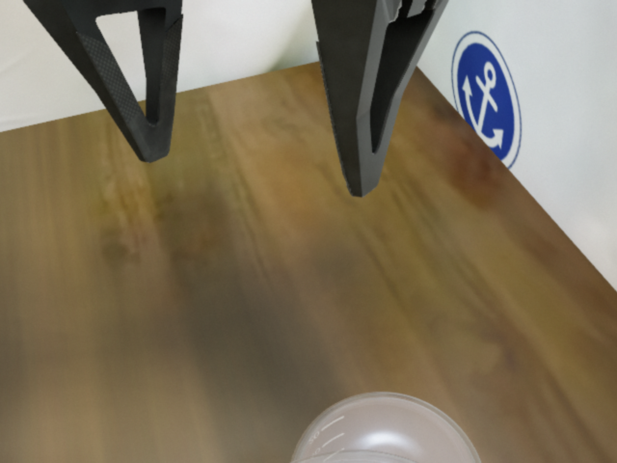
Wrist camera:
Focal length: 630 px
Pixel (x=486, y=150) is at a depth of 0.546 m.
The camera sees pixel (x=137, y=253) at a depth of 0.479 m.
Comparing how far pixel (x=32, y=306) and pixel (x=541, y=448) are from the camera, the farther is pixel (x=32, y=306).
